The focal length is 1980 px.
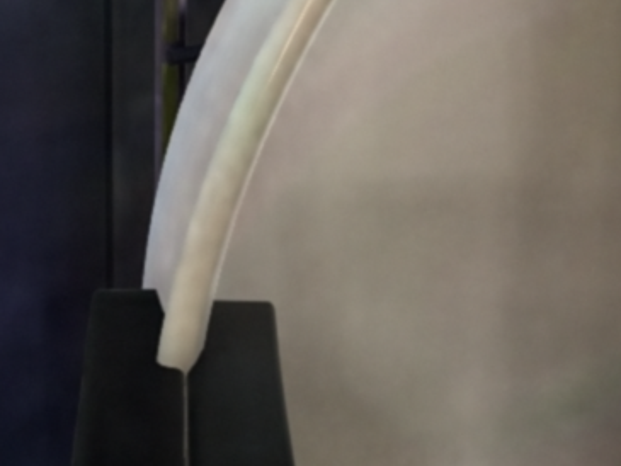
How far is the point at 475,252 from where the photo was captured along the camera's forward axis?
20.9 centimetres

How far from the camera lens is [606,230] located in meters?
0.218

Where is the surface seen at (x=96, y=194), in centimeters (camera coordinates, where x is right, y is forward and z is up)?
(-3.0, 27.4, 0.5)

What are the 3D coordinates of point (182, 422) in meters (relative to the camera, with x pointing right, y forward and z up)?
(-0.009, 0.134, -0.013)

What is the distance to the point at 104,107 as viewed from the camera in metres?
0.270

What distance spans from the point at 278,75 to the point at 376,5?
0.056 meters

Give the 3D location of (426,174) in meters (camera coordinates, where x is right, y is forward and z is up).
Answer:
(0.012, 0.201, 0.006)

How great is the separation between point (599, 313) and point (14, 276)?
8.8 cm

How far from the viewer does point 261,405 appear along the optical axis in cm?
13.7

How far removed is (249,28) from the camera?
5.78 inches

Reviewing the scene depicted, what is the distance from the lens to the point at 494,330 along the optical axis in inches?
8.45

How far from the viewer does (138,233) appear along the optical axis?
0.278 meters

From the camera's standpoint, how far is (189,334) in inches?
5.52

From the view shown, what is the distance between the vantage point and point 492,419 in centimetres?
21.9
